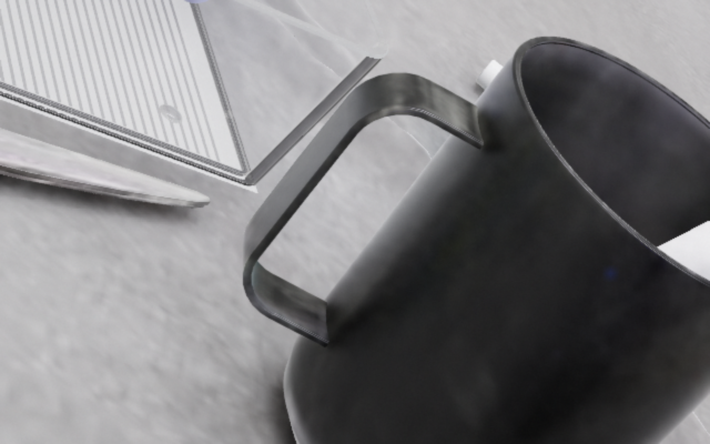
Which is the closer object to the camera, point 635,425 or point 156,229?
point 635,425

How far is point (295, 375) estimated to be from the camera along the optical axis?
0.50m

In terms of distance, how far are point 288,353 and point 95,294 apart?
56 mm

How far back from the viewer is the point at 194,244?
54.1 centimetres

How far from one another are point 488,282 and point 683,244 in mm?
54

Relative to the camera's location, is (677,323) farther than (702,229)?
No

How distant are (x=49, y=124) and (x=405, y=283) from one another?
4.72 inches

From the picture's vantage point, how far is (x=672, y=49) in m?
0.86

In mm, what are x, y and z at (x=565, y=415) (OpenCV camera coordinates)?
(45, 41, 459)

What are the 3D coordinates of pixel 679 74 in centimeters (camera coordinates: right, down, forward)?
(12.7, -5.8, 84.4)

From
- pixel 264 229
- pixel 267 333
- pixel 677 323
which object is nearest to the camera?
pixel 677 323

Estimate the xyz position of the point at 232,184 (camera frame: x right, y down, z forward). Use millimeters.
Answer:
(-33, -10, 575)

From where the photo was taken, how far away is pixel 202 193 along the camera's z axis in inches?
22.13

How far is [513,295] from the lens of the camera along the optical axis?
0.45m

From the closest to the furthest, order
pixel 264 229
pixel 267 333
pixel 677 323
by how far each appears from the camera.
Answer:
pixel 677 323
pixel 264 229
pixel 267 333

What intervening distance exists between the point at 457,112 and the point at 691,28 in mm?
454

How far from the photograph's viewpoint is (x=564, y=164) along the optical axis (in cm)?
44.0

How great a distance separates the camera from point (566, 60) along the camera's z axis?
0.50 metres

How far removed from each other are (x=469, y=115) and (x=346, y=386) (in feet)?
0.22

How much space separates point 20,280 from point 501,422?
0.11m

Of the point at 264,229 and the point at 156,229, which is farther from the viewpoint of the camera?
the point at 156,229

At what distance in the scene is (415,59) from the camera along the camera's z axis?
0.70m

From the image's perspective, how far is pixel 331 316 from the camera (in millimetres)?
491
